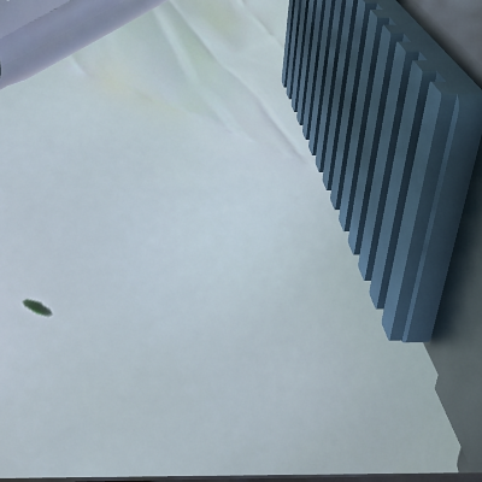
left/right distance from the fingertips to pixel x=21, y=30
A) left by 3.2 centimeters B) right by 3.2 centimeters
-> A)
pointing line of jaws within 5 centimeters of pixel x=137, y=5
A) No B) Yes
-> B)
Relative to the hand, does pixel x=101, y=6 fall on the left or right?
A) left B) right
-> A)
Does the TCP fall short of pixel x=137, y=5 after 26 centimeters along its heading?
A) Yes B) No
-> B)
